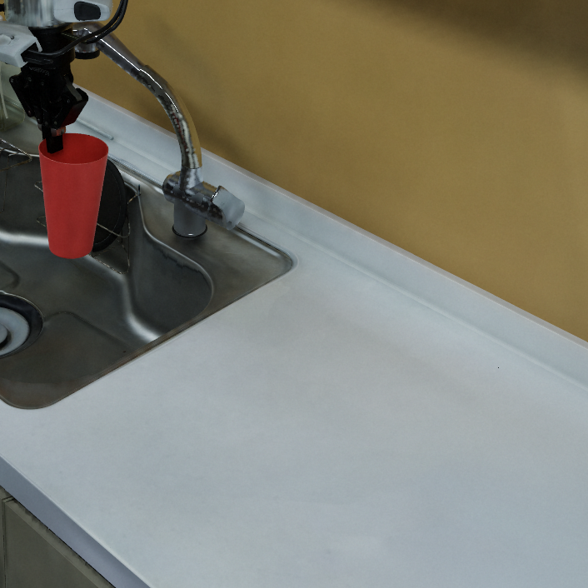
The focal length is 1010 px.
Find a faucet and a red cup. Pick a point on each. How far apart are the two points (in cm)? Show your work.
Faucet: at (196, 202), depth ≈ 151.5 cm
Red cup: at (73, 188), depth ≈ 129.1 cm
Offset across the image ≈ 13.5 cm
Depth offset = 151.5 - 129.1 = 22.4 cm
Distance = √(offset across the image² + depth offset²) = √(13.5² + 22.4²) = 26.2 cm
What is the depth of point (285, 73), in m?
1.51
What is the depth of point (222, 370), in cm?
127.2
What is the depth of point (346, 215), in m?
1.52
